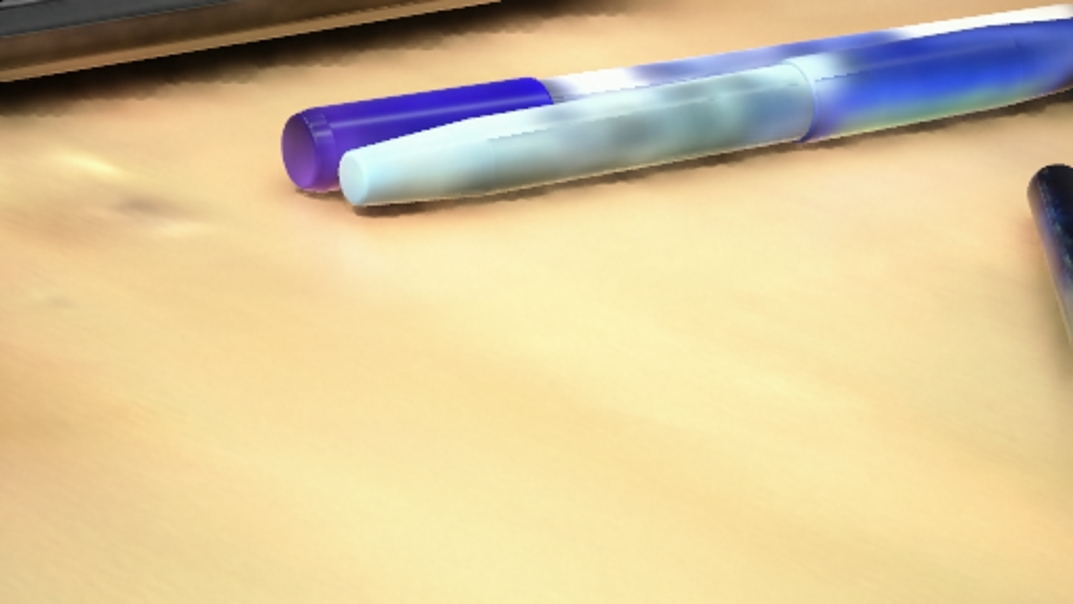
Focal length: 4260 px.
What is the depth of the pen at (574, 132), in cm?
60.1
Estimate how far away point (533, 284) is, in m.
0.556
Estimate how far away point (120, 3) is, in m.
0.636
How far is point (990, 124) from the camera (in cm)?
63.3
